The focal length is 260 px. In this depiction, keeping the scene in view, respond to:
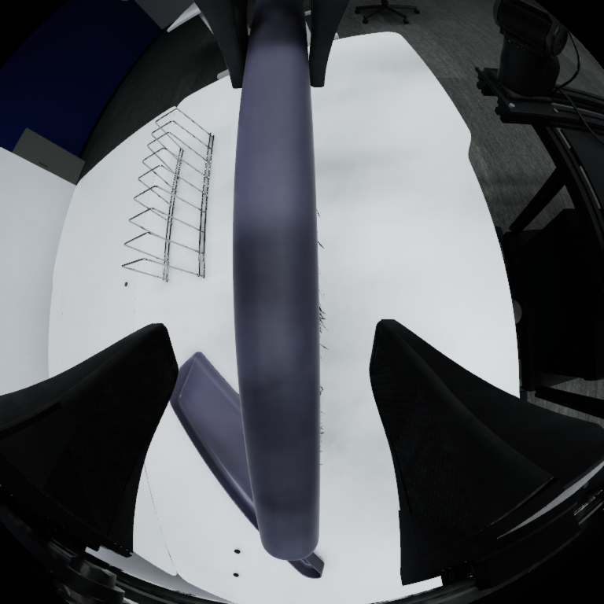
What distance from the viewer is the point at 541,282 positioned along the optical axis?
21.09 inches

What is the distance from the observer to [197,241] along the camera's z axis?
0.386m

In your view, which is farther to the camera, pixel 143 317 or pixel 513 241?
pixel 513 241

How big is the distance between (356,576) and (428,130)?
0.649 meters

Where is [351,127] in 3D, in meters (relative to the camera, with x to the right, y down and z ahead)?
(0.076, -0.266, 0.333)

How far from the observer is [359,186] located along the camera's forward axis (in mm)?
313

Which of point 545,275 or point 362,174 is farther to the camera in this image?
point 545,275

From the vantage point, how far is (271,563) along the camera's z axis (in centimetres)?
25.9

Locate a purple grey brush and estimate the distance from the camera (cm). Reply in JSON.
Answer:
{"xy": [270, 252], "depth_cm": 7.4}

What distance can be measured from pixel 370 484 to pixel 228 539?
26.3 cm

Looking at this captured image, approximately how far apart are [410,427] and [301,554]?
0.088 metres

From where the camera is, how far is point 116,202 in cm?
51.8

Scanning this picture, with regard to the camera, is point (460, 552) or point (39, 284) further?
point (39, 284)

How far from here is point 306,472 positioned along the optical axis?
0.078 m

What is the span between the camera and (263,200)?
74 mm

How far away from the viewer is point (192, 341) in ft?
1.173

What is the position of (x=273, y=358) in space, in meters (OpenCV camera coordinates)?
(-0.008, 0.016, 0.075)

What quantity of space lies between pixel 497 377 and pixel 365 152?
1.084 ft
